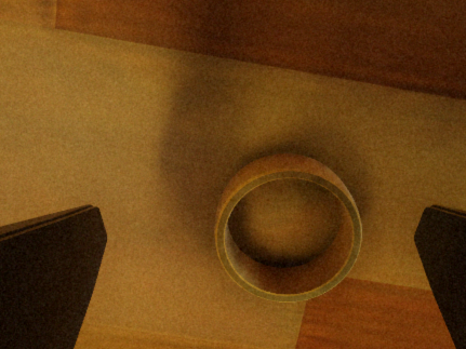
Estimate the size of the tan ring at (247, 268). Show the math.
Actual size: about 4.1 cm
Edge pixels: (288, 153), (288, 302)
Size in pixels = 302 - 153 = 149 px
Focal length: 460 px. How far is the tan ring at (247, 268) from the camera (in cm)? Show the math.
Depth = focal length * actual size / size in pixels = 460 * 4.1 / 149 = 12.7 cm
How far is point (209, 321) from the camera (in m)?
0.14
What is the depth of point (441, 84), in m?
0.13
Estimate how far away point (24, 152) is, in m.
0.13
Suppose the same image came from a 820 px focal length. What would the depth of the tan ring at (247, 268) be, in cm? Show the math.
Depth = focal length * actual size / size in pixels = 820 * 4.1 / 149 = 22.6 cm
